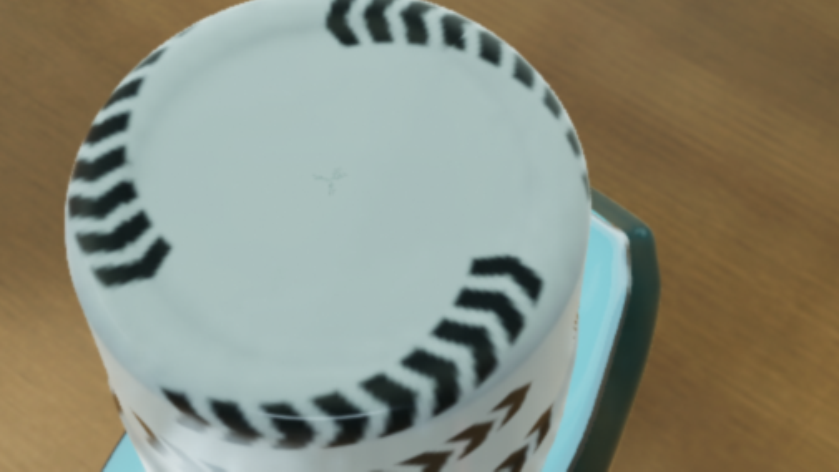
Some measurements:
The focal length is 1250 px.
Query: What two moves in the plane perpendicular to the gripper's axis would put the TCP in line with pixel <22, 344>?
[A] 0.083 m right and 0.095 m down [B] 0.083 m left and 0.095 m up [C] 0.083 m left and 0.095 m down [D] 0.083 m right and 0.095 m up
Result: C
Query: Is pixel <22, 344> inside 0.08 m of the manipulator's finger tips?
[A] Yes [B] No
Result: B
